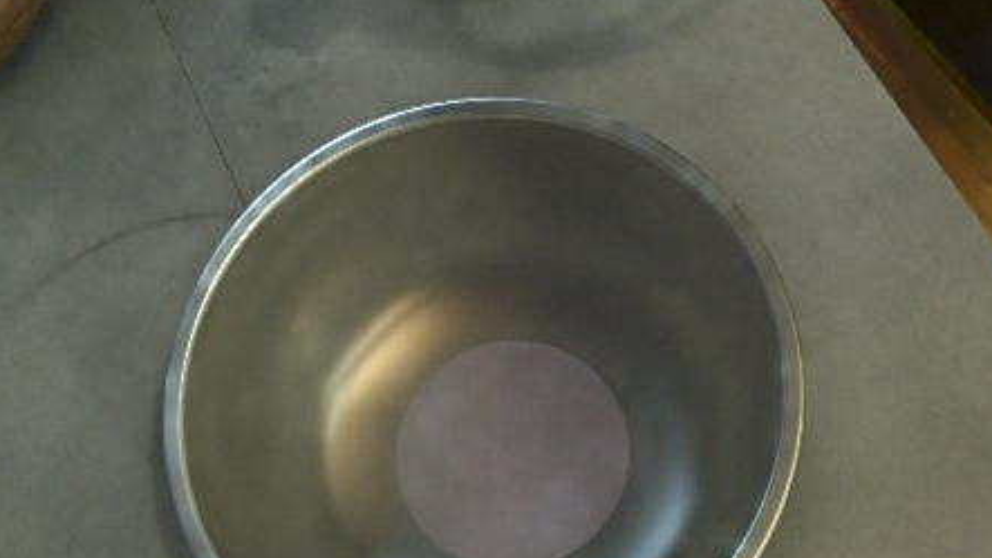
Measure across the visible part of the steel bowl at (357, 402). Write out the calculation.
Actual size ≈ 19.5 cm
Edge pixels: (164, 412), (805, 412)
Size in the image = 805 − 164 = 641 px
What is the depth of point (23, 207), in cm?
67.5
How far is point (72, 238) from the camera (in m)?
0.662
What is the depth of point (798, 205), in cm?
57.6
